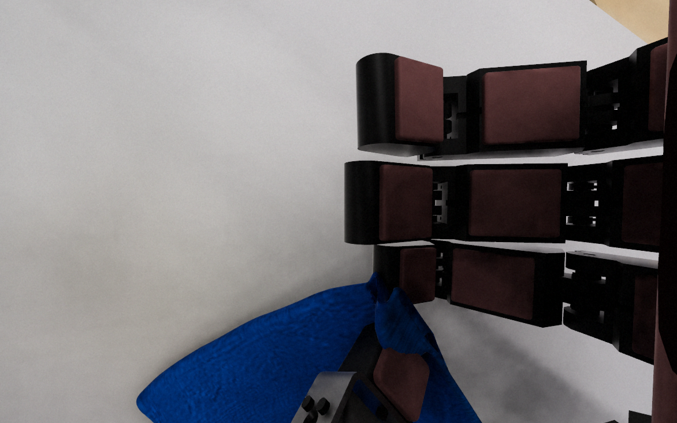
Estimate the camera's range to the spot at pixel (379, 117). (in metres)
0.075 metres.

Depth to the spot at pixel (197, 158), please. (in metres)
0.166 metres.

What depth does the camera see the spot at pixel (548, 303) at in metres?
0.097 metres.

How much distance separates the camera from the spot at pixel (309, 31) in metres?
0.179 metres.

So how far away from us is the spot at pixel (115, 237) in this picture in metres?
0.158 metres.

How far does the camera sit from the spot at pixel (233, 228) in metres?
0.164 metres.

